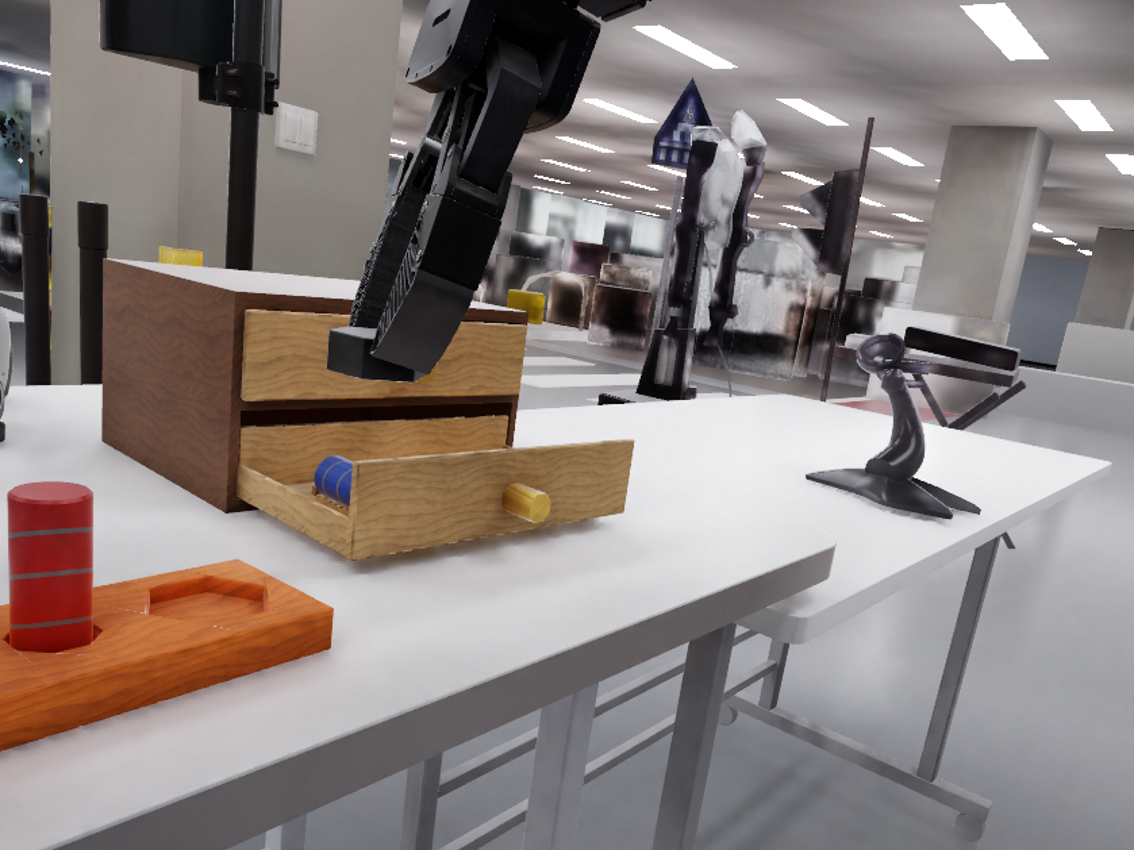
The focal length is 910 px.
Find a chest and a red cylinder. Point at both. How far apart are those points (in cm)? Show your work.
Chest: pixel (435, 473), depth ~ 45.6 cm
Red cylinder: pixel (49, 606), depth ~ 28.8 cm
Difference in the image plane ~ 10.7 cm
Depth difference = 45.6 - 28.8 = 16.8 cm
Distance = sqrt(difference in the image plane**2 + depth difference**2) = sqrt(10.7**2 + 16.8**2) = 19.9 cm
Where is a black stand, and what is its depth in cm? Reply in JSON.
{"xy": [876, 353], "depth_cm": 102.9}
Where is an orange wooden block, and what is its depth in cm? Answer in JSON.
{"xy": [243, 614], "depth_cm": 35.4}
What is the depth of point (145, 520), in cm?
47.5
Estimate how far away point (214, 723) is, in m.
0.296
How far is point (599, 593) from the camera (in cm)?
46.0
